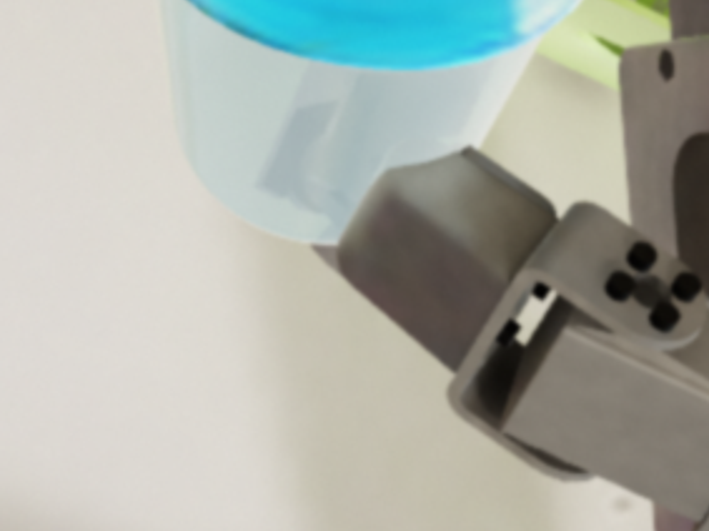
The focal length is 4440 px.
Distance between the spot at pixel [492, 229] and the spot at pixel [562, 351] please
I need it in centimeters. Number only.

2.0

How much distance separates the camera from the spot at pixel [414, 251] in centimeters? Number only.

60.2

What's the range from the camera to the spot at pixel [489, 417] in centimeters? Number only.

61.3

Estimate the distance from the camera to the spot at pixel [492, 229]. I need it in centimeters. Number only.

60.0

Is the spot at pixel [630, 231] more than 90 centimetres from where the picture was taken? Yes or no?

no

What is the depth value of the spot at pixel [562, 351] in centimeters? Number only.

59.4

how far away is the spot at pixel [497, 409] from the camera in this shot
I need it in centimeters. Number only.

61.4

